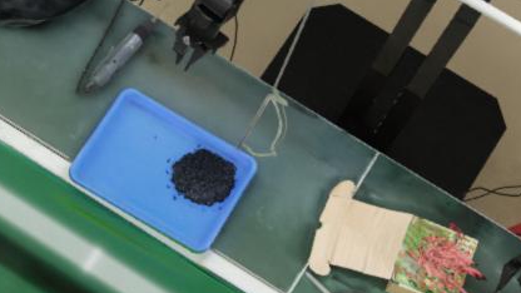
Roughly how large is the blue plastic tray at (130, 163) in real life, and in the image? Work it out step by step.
Physical size ≈ 33.4 cm
Edges: (95, 129), (231, 210)
Size in pixels = √((231 − 95)² + (210 − 129)²) = 158 px
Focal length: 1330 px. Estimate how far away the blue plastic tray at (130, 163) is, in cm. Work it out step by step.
Depth = focal length × physical size ÷ size in pixels = 1330 × 33.4 ÷ 158 = 281.2 cm
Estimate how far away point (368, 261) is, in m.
2.741
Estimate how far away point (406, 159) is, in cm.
340.8
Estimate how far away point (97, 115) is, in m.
2.844
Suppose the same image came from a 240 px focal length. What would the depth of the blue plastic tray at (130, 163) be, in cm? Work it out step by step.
Depth = focal length × physical size ÷ size in pixels = 240 × 33.4 ÷ 158 = 50.7 cm
